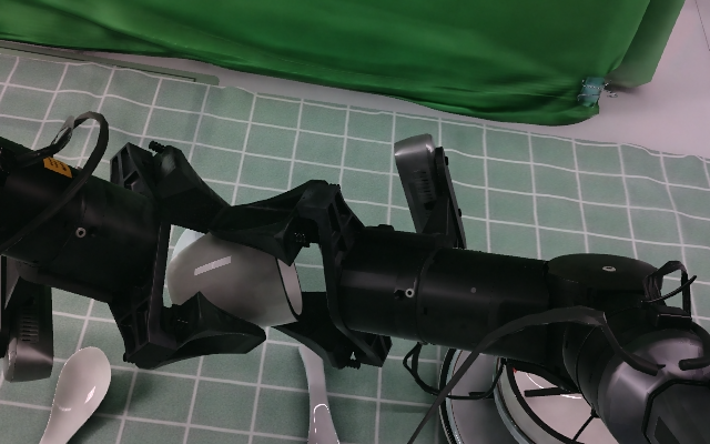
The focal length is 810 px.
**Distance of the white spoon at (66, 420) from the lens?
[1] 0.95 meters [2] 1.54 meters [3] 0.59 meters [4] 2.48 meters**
[3] 0.59 meters

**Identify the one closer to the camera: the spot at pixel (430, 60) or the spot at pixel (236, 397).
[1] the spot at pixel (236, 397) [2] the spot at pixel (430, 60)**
[1] the spot at pixel (236, 397)

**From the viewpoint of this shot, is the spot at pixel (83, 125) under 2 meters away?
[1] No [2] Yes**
[2] Yes

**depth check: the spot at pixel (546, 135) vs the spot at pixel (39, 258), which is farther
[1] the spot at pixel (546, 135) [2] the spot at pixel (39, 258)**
[1] the spot at pixel (546, 135)

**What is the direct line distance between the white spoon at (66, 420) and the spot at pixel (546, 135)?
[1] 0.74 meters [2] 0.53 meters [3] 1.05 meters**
[2] 0.53 meters

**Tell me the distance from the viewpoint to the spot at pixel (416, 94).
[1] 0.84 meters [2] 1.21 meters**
[1] 0.84 meters

